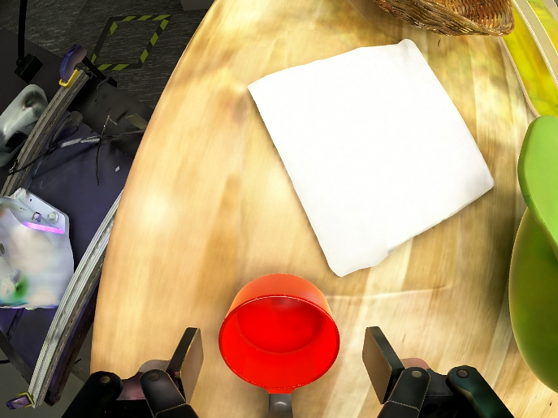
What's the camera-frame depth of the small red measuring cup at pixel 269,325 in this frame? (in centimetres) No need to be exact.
16 cm

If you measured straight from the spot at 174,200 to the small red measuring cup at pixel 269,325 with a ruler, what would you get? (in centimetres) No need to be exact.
10 cm

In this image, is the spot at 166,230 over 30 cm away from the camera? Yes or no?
no

